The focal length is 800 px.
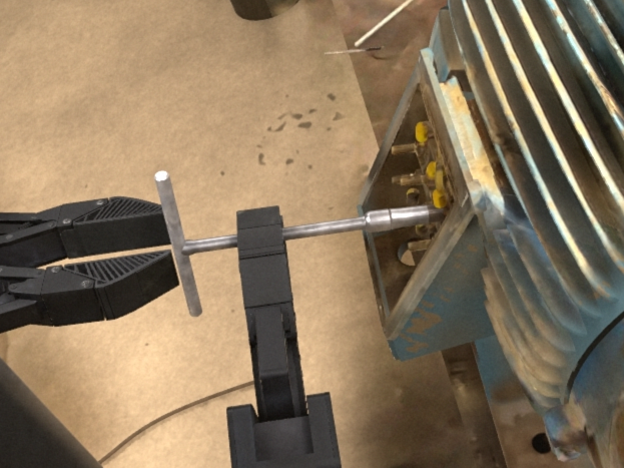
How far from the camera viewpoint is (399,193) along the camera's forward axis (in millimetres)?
593

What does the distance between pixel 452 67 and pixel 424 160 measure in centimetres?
6.4

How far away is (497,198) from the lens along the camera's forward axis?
1.479 feet

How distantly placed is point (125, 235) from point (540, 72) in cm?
27.2

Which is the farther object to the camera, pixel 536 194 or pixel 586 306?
pixel 536 194

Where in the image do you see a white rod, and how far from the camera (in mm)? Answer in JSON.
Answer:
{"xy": [379, 26], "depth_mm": 962}

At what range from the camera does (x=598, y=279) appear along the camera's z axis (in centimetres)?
38.6

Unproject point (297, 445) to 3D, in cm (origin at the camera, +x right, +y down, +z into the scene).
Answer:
(-0.7, 10.6, 40.2)

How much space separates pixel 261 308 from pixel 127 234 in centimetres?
11.9

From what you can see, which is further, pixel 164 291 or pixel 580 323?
pixel 164 291

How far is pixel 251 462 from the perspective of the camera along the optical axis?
390 mm

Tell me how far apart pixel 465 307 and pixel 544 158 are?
0.400ft

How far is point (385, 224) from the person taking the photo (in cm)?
48.5

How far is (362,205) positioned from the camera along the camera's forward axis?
0.605 metres

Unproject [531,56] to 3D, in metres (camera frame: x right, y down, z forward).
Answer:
(0.132, -0.107, 0.482)

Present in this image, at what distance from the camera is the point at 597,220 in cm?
38.7

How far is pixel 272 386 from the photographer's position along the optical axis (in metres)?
0.400
